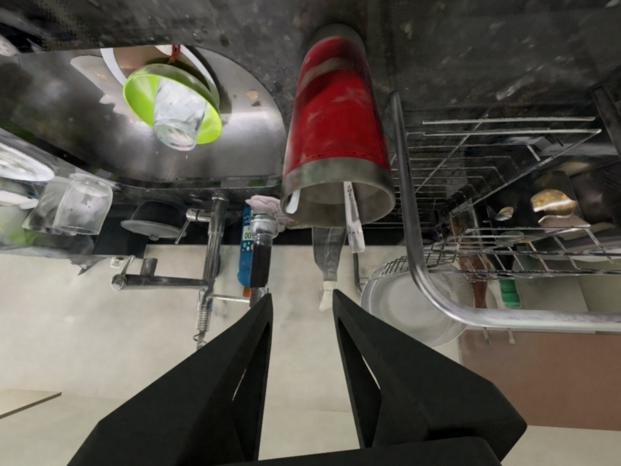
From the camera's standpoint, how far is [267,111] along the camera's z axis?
463mm

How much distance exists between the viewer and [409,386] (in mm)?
40

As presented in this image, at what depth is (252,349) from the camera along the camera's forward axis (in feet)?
0.23

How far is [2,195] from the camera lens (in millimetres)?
478

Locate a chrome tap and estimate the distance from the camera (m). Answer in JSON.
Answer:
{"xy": [260, 227], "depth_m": 0.325}

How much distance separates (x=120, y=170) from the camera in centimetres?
48.7

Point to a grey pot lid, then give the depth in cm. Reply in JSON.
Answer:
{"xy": [153, 231], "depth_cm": 53.9}

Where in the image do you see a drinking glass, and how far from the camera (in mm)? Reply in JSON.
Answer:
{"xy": [87, 199], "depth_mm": 431}

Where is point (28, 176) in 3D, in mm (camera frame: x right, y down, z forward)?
(-606, -122, 427)

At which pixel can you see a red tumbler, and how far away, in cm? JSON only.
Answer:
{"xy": [318, 155], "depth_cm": 13.2}

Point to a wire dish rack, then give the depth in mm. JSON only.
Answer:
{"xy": [528, 320], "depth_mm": 165}

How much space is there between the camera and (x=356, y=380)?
0.08 m

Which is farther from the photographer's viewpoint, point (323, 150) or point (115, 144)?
point (115, 144)

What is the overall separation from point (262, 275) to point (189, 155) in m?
0.42

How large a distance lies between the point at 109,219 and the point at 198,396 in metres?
0.80

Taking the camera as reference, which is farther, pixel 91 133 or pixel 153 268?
pixel 91 133

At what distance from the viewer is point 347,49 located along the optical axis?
0.17 m

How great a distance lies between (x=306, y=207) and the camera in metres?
0.21

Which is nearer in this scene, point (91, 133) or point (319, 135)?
point (319, 135)

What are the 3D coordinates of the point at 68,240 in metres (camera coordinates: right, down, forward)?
(-0.697, 0.020, 0.567)

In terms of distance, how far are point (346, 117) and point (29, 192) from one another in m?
0.77

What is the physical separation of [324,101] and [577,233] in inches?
18.65
